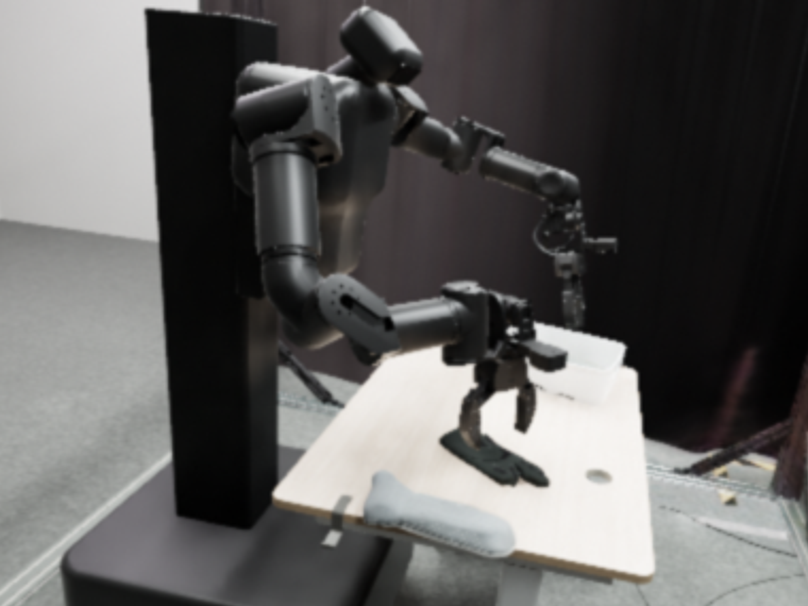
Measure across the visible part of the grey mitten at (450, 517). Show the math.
Real size: about 23.0 cm
Endpoints: (368, 495), (516, 535)
Size in the image = sqrt((516 - 368)^2 + (535 - 495)^2) = 153 px
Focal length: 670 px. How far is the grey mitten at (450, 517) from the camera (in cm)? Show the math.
Depth = focal length * real size / size in the image = 670 * 23.0 / 153 = 100.7 cm
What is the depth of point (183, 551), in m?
1.368
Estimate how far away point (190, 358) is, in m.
1.335
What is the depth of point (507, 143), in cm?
260.3
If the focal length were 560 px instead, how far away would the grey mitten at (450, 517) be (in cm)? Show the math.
Depth = focal length * real size / size in the image = 560 * 23.0 / 153 = 84.2 cm
